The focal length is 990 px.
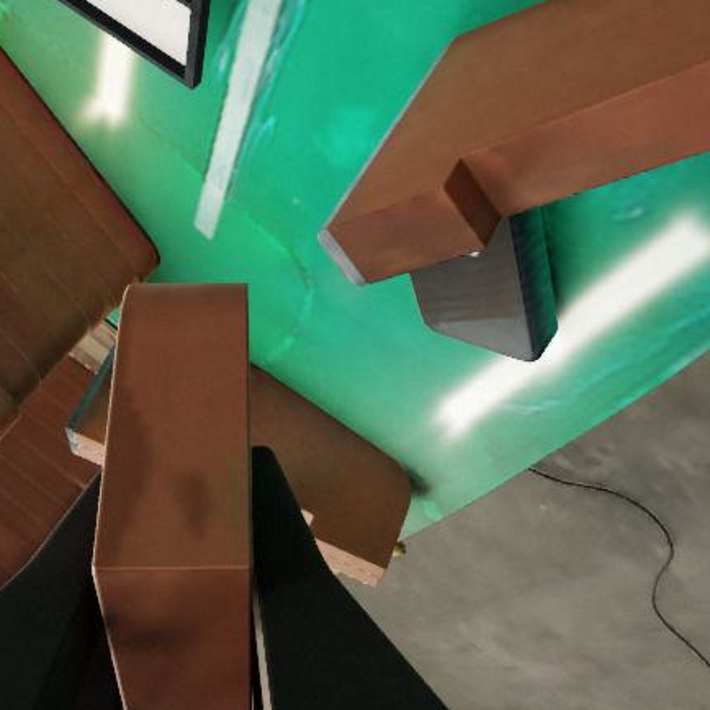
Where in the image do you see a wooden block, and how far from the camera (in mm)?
(179, 334), 112 mm

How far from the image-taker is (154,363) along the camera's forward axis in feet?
0.359

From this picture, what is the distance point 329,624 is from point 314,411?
363 millimetres

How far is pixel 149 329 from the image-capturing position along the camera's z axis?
113mm

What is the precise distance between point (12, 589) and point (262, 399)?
1.179ft

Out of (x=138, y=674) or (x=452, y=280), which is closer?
(x=138, y=674)

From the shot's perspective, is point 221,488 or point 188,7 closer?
point 221,488

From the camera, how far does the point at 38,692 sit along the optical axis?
8.4 centimetres

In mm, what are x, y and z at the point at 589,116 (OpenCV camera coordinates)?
(39, -40, 168)

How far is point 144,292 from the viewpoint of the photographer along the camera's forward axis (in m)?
0.119

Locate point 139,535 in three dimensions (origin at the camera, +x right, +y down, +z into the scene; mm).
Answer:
(-21, 17, 96)

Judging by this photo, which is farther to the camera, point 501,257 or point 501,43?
point 501,257

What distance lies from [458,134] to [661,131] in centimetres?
4.1

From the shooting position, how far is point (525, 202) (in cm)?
18.6

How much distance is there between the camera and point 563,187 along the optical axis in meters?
0.180

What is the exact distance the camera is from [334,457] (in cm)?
45.0

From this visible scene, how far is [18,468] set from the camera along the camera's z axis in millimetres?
573

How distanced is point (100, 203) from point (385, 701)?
1.167 ft
